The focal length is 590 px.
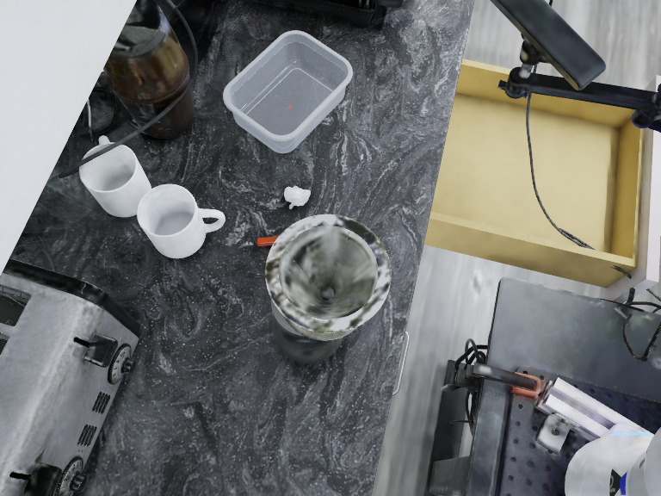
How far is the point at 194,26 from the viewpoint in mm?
1004

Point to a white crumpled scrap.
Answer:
[299,194]

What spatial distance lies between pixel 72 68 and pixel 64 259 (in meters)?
0.53

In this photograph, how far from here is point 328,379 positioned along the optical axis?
0.79 meters

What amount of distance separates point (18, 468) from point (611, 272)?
0.89 metres

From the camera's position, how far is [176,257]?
826 mm

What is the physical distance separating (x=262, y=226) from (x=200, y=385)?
242 mm

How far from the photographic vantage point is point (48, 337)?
1.995 ft

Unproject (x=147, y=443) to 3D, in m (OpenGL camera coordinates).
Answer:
(-0.234, -0.249, -0.749)

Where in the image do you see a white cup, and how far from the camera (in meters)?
(165,230), 0.853 meters

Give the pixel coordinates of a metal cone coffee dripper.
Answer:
(312, 273)

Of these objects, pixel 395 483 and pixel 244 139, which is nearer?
pixel 244 139

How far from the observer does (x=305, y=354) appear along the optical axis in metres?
0.75

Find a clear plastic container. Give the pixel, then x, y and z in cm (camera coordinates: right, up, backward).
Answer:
[281,110], at (-8.0, 22.1, -94.2)

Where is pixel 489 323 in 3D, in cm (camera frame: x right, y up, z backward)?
(46.7, -22.1, -172.3)

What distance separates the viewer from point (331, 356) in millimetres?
797

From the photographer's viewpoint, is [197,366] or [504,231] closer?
[197,366]

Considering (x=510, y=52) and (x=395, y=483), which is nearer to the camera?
(x=395, y=483)

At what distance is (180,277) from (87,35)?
490 mm

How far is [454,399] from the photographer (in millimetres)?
1559

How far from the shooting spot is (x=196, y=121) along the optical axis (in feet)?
3.06
